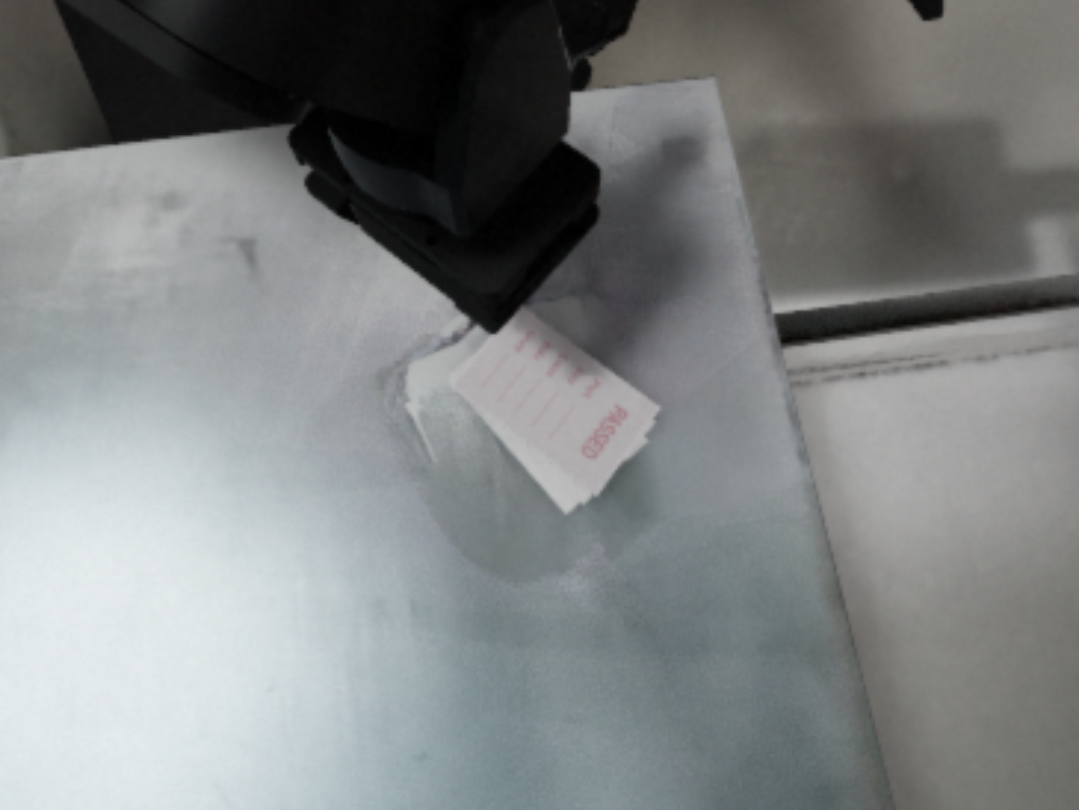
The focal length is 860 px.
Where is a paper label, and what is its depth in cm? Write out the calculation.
Position in the image: (569, 418)
Edge pixels: (488, 346), (626, 449)
Span in pixels = √((626 − 488)² + (449 − 346)²) = 172 px
Real span ≈ 8.9 cm
Depth = focal length × real span ÷ span in pixels = 860 × 8.9 ÷ 172 = 44.5 cm
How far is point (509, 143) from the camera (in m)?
0.258
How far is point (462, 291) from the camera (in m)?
0.316
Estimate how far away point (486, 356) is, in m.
0.447
